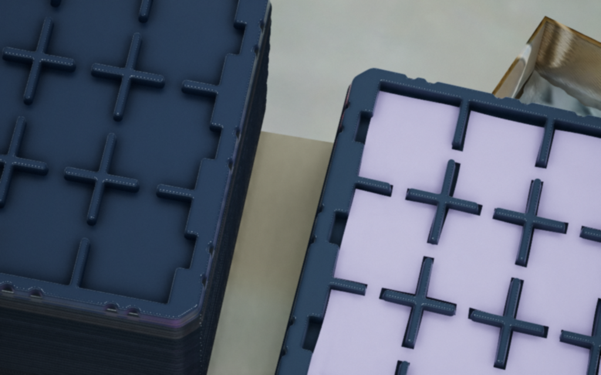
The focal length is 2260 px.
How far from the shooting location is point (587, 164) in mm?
2124

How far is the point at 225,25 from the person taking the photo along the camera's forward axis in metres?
2.062

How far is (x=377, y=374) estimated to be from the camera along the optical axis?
202.8 centimetres

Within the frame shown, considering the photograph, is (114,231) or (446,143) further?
(446,143)

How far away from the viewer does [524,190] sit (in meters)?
2.111

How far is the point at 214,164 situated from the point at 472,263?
265mm

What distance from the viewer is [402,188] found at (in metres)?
2.106

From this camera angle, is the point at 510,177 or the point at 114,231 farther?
the point at 510,177

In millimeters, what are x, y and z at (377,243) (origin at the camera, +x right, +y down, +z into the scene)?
(71, 52, 2082)

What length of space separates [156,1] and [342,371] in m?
0.378

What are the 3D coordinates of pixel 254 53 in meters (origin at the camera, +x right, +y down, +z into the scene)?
(-0.041, -0.121, 2.038)

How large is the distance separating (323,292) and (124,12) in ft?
1.029

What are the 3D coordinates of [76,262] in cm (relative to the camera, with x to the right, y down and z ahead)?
(-19.2, 6.5, 194.6)

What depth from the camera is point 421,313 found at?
2.057 m

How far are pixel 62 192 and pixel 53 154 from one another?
3.8 cm

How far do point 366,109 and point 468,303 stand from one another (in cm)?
21.3

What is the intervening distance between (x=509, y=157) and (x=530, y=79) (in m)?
0.584

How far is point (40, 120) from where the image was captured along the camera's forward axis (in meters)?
2.014

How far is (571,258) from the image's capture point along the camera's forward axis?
6.829ft

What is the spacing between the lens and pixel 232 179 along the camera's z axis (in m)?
2.004
